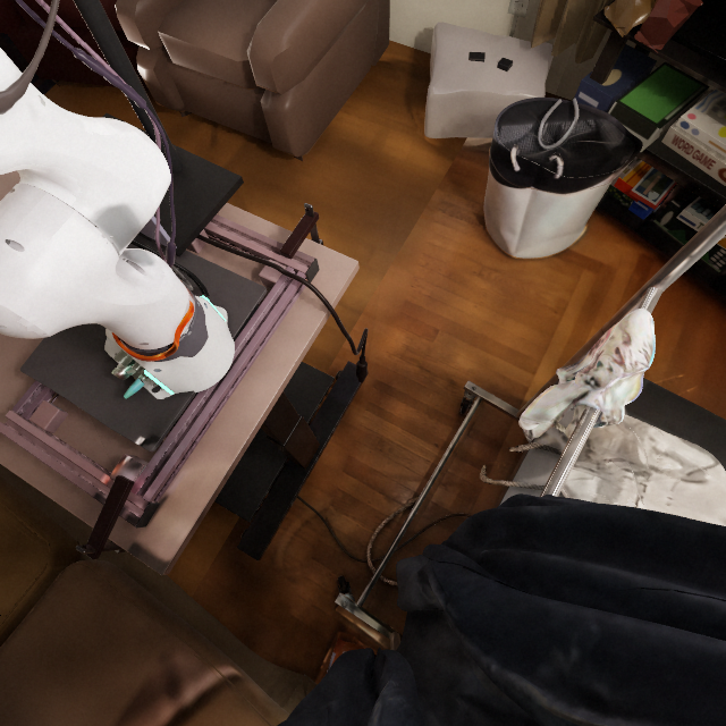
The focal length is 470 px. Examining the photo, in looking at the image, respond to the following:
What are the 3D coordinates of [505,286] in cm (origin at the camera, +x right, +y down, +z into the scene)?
(51.2, -27.5, 168.9)

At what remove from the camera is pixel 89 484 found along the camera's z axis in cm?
72.9

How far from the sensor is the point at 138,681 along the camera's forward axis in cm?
89.3

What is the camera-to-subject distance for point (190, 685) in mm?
900

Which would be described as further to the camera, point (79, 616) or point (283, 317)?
point (79, 616)

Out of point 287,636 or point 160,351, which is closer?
point 160,351

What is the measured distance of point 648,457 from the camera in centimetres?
98.3

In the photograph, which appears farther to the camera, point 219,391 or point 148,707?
point 148,707

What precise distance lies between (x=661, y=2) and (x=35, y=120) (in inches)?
62.18

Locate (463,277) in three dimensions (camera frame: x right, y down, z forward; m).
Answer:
(0.366, -0.312, 1.711)

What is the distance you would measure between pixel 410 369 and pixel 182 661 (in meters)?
1.014

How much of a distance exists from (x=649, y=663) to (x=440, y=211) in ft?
5.812

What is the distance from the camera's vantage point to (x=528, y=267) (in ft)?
5.626

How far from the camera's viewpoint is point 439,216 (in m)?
1.817

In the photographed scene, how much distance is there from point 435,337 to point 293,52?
1.039 m

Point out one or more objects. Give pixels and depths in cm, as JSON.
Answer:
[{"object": "laundry basket", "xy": [547, 167], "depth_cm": 138.0}, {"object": "white patterned cloth", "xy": [619, 365], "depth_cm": 63.5}, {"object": "metal clothes rack", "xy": [474, 390], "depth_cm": 142.7}]

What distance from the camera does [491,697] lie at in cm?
40.0

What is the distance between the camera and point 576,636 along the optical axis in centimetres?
28.7
